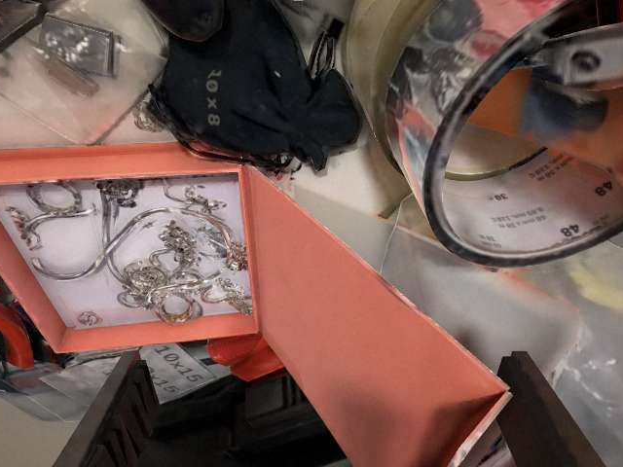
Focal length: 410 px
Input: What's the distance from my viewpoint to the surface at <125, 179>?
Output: Looks like 19.8cm.
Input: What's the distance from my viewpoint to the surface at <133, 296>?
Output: It's about 24.8cm away.
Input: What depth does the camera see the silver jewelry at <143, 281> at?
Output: The depth is 24.1cm.
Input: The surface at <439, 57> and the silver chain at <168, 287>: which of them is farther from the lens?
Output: The silver chain at <168, 287> sits farther back.
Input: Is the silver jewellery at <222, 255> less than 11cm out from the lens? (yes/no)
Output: No
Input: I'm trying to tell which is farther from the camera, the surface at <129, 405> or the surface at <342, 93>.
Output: The surface at <342, 93>.
